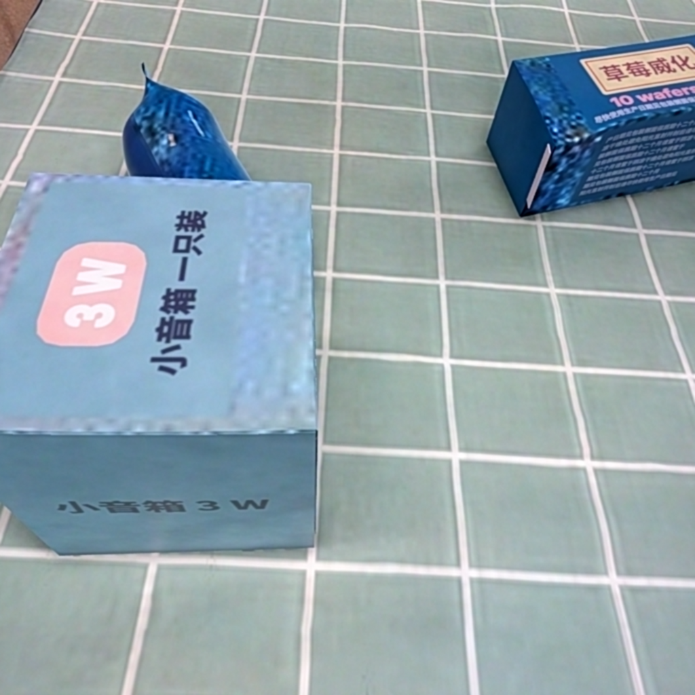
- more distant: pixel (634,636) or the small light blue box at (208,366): pixel (634,636)
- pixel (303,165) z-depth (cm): 28.2
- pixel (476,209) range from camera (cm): 27.5
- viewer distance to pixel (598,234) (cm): 27.2
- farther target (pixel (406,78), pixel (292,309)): pixel (406,78)
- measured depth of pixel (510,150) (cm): 27.6
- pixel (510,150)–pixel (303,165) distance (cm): 9.6
